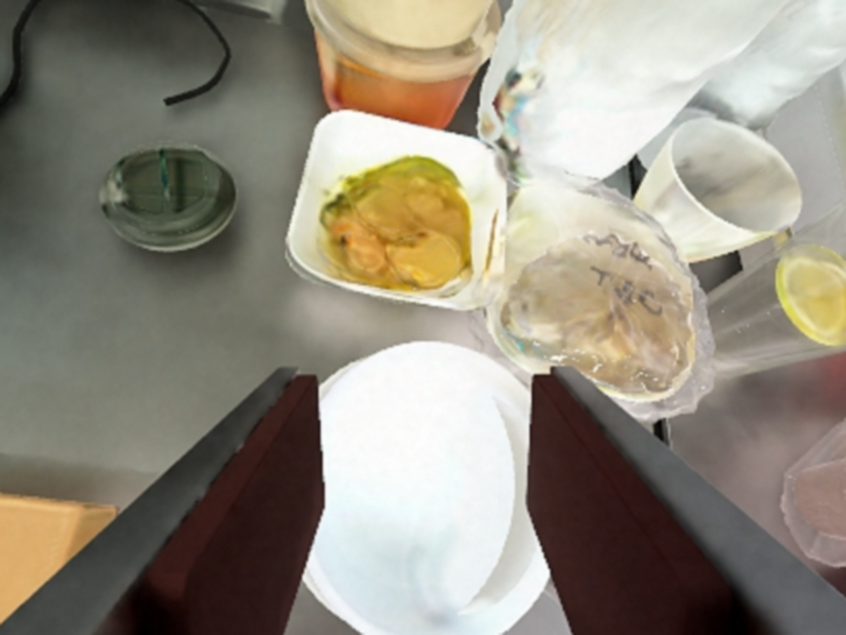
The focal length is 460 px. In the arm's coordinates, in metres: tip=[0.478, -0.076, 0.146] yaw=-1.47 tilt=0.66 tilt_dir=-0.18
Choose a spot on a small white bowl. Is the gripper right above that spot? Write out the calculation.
Small white bowl: at (408, 485)
Spot straight below the gripper: (357, 484)
Error right in the image ≈ 0.022 m
Error up in the image ≈ 0.000 m
Image right, in the arm's axes = (cos(yaw), sin(yaw)) = (cos(-1.47), sin(-1.47)) = (0.101, -0.995)
Image up, in the arm's axes = (-sin(yaw), cos(yaw)) = (0.995, 0.101)
Move = error right × image right + error up × image up = 0.022 × (0.101, -0.995) + 0.000 × (0.995, 0.101) = (0.002, -0.022) m
Goal = tip + move = (0.478, -0.076) + (0.002, -0.022) = (0.480, -0.098) m
Distance to move = √(0.002² + (-0.022)²) = 0.022 m
Lined up (within 0.02 m)? 0.022 ≥ 0.02, so no
